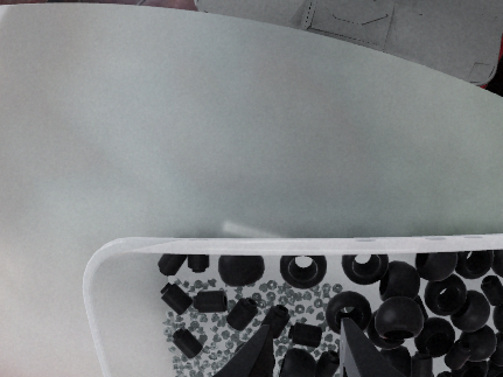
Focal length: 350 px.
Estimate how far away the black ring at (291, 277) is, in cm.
12.9
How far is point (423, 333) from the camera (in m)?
0.130
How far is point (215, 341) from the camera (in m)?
0.141
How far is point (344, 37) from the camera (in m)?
0.478
